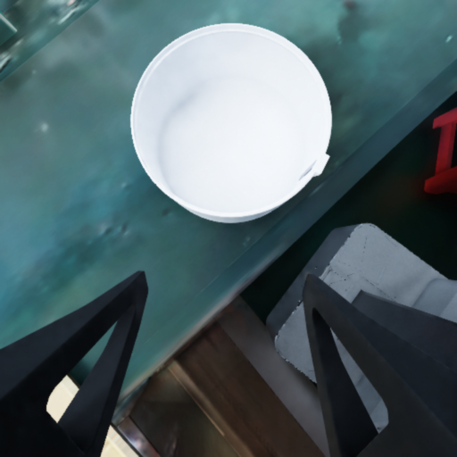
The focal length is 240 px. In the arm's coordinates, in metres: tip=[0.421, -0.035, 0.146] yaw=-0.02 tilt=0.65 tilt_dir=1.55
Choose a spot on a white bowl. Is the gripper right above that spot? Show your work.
White bowl: pixel (191, 127)
Going straight down, the gripper lands at: (227, 261)
Gap right in the picture ≈ -0.050 m
Gap up in the picture ≈ 0.154 m
Picture right, in the arm's axes = (cos(yaw), sin(yaw)) = (cos(-0.02), sin(-0.02)) = (1.000, -0.020)
Picture up, in the arm's axes = (-sin(yaw), cos(yaw)) = (0.020, 1.000)
Move = gap right × picture right + gap up × picture up = -0.050 × (1.000, -0.020) + 0.154 × (0.020, 1.000) = (-0.047, 0.155) m
Goal = tip + move = (0.421, -0.035) + (-0.047, 0.155) = (0.374, 0.120) m
Distance to move = √((-0.047)² + 0.155²) = 0.162 m
Lined up (within 0.02 m)? 0.162 ≥ 0.02, so no
